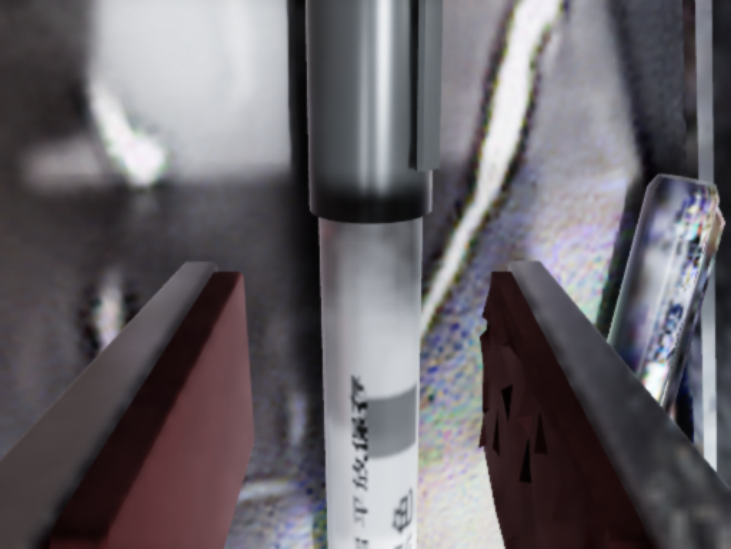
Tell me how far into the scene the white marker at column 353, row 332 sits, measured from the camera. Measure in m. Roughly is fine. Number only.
0.09
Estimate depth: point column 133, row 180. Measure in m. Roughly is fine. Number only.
0.09
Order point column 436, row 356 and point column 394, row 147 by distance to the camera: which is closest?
point column 394, row 147
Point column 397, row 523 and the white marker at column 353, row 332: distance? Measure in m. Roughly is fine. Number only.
0.03
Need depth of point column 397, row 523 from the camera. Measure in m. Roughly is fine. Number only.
0.10
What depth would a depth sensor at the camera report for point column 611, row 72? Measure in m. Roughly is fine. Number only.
0.10
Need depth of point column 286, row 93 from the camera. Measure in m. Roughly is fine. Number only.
0.09
